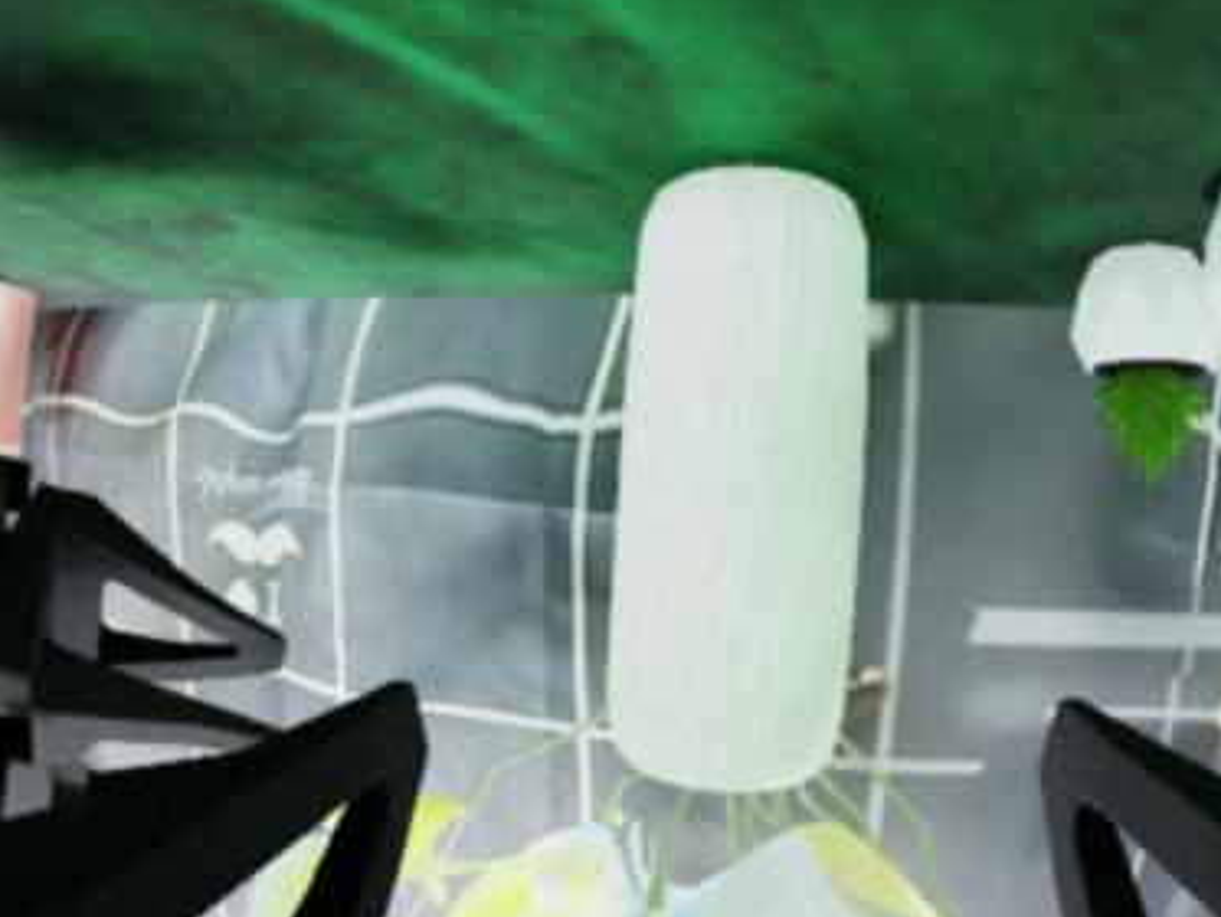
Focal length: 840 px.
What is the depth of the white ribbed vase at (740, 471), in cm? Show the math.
Real size ≈ 17.7 cm
Endpoints: (721, 791), (760, 167)
Size in pixels = √((760 - 721)² + (791 - 167)²) = 625 px
Distance from the camera = focal length · real size / size in pixels = 840 · 17.7 / 625 = 23.8 cm
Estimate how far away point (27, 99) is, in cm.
18.3
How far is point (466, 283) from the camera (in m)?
0.42
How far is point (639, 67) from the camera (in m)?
0.18
